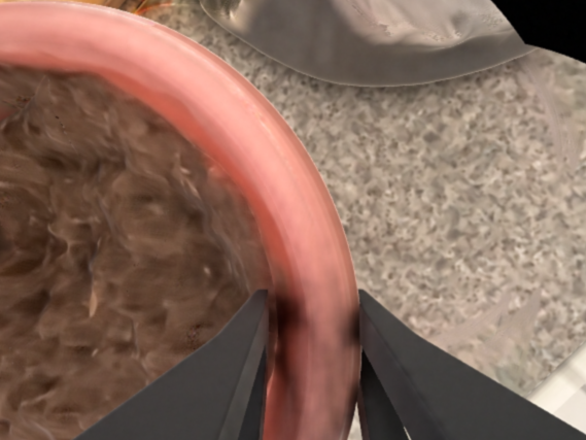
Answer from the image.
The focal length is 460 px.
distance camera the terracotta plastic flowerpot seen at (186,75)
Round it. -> Around 10 centimeters.
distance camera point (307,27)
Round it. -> Around 23 centimeters.
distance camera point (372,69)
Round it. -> Around 24 centimeters.
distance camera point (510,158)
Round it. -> Around 26 centimeters.
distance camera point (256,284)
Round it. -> Around 13 centimeters.
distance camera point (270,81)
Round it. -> Around 28 centimeters.
